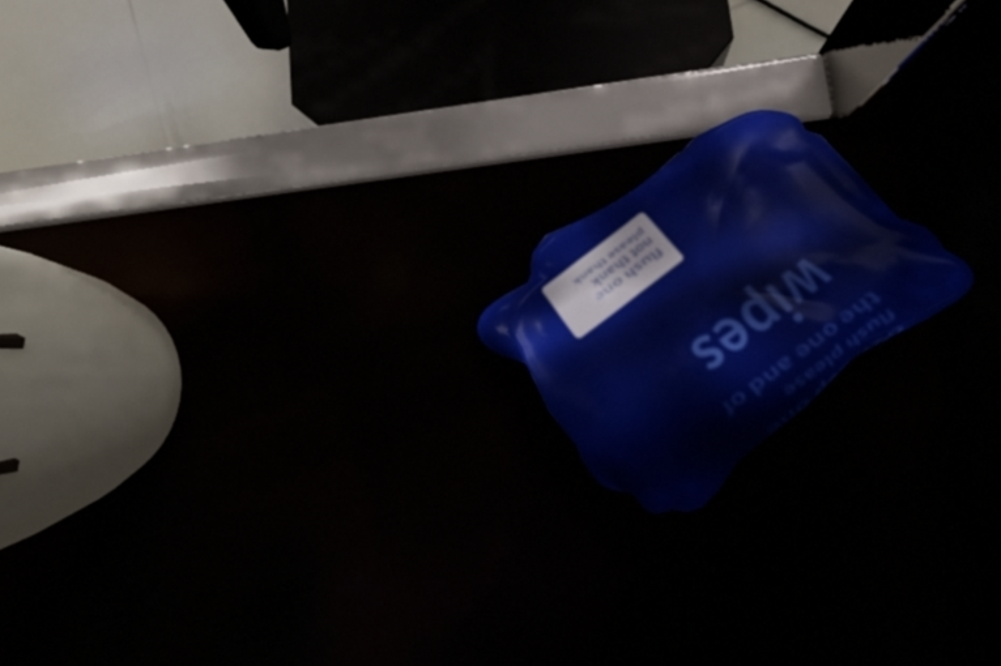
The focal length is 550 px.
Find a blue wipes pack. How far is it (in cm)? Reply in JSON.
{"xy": [769, 307], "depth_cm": 13.2}
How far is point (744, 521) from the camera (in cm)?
14.7
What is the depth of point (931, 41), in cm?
11.1
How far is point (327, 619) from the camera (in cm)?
15.5
